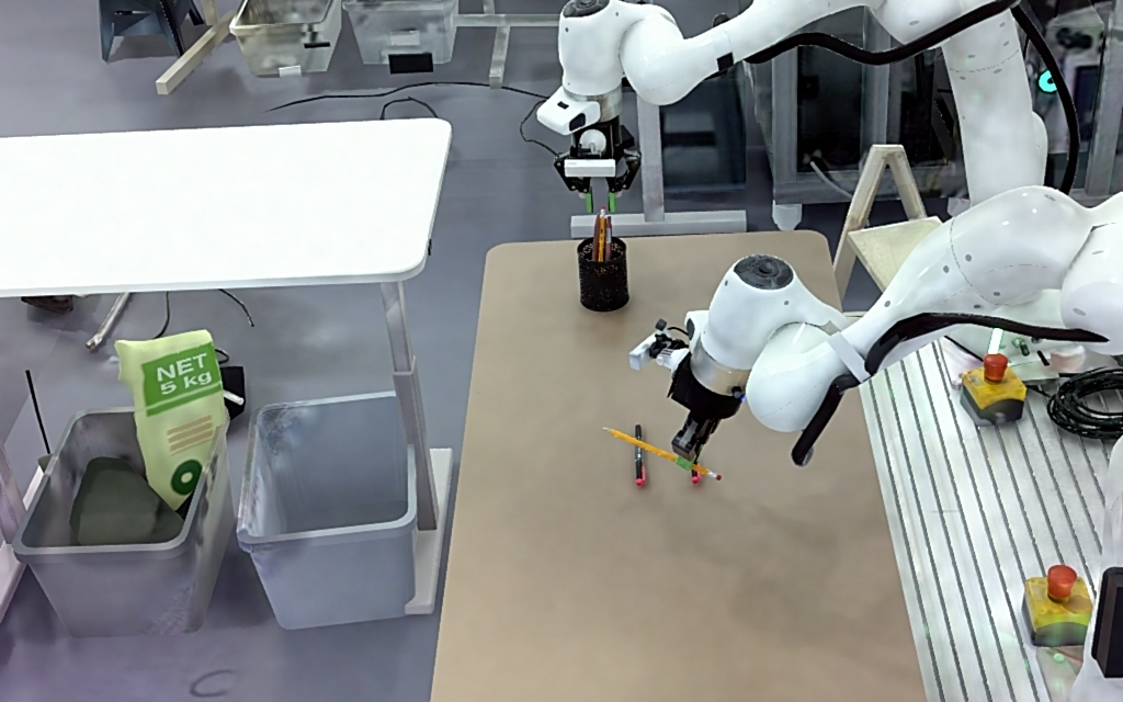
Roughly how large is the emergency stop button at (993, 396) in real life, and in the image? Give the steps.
Actual span: about 9.9 cm
Edges: (976, 368), (1009, 422)
Span in pixels = sqrt((1009 - 976)^2 + (422 - 368)^2) = 63 px
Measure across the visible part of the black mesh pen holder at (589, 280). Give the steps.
Actual span: about 7.9 cm
Edges: (579, 275), (627, 273)
Span in pixels = sqrt((627 - 579)^2 + (275 - 273)^2) = 48 px
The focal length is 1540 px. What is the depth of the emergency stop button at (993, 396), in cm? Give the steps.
Distance from the camera = focal length * actual span / span in pixels = 1540 * 9.9 / 63 = 242.0 cm
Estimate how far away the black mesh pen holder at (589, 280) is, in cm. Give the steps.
Distance from the camera = focal length * actual span / span in pixels = 1540 * 7.9 / 48 = 253.5 cm
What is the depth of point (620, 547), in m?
2.087
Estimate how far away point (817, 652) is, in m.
1.910
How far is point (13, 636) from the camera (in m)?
3.292
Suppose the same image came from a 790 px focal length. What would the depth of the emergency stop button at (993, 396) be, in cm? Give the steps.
Distance from the camera = focal length * actual span / span in pixels = 790 * 9.9 / 63 = 124.1 cm
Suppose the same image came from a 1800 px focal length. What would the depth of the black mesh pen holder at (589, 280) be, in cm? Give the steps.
Distance from the camera = focal length * actual span / span in pixels = 1800 * 7.9 / 48 = 296.2 cm
